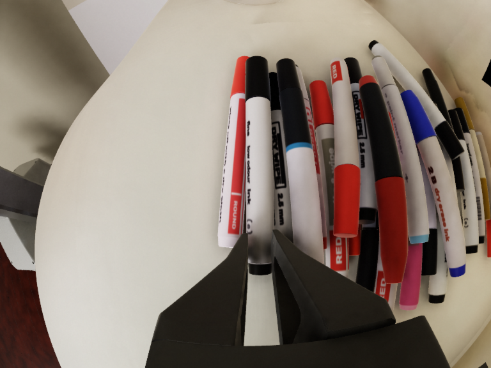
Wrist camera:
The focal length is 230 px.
<question>Which way is the blue capped marker seen at (436,183), left or right of the gripper jaws?</question>
<answer>Right.</answer>
<question>how to center the jaws on the black marker seen at (373,115)? left or right, up or down, how much
In centimetres, please.</question>
<answer>Right: 7.2 centimetres, up: 6.5 centimetres.</answer>
<question>Is the blue capped marker seen at (436,183) higher or lower than the gripper's aim point in the wrist camera, and by what distance? In centimetres, please.</question>
<answer>Up: 2.9 centimetres.</answer>
<question>How far forward of the tool tip is the black marker seen at (373,115), along the tool axis? In centimetres, please.</question>
<answer>3.4 centimetres.</answer>
